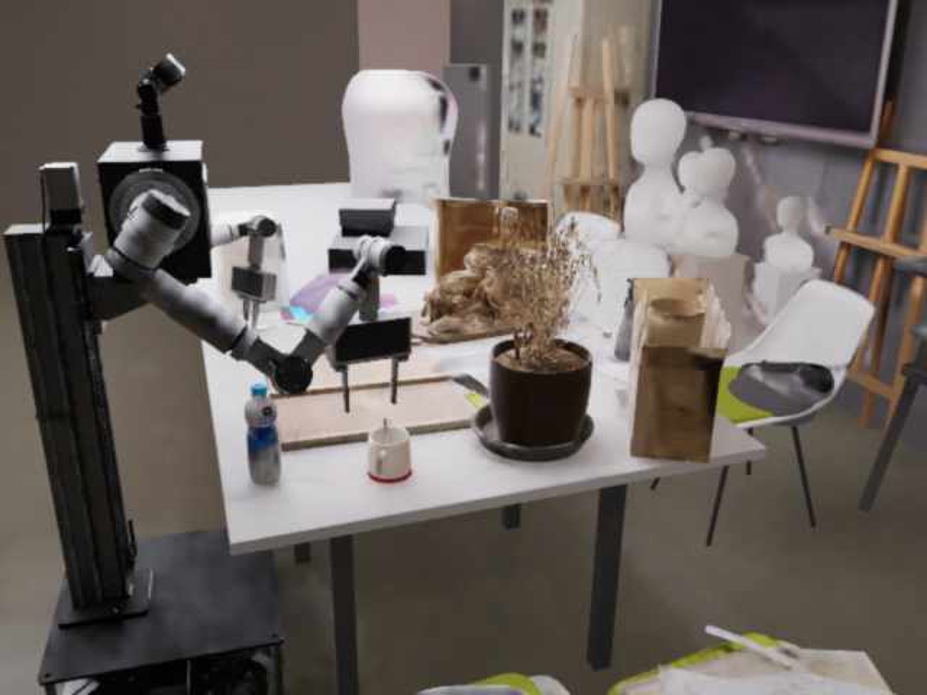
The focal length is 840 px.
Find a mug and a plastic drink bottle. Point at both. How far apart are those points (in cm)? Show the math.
Mug: at (399, 461), depth ≈ 168.9 cm
Plastic drink bottle: at (259, 411), depth ≈ 162.0 cm
Difference in the image plane ≈ 28.3 cm
Depth difference = 168.9 - 162.0 = 6.9 cm
Total distance = √(difference in the image plane² + depth difference²) = √(28.3² + 6.9²) = 29.1 cm
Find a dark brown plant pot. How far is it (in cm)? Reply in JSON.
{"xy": [548, 372], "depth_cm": 172.4}
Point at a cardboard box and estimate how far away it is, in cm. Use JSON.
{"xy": [687, 401], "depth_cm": 174.9}
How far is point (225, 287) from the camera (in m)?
2.639
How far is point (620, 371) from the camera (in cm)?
226.0
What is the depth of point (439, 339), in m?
2.436
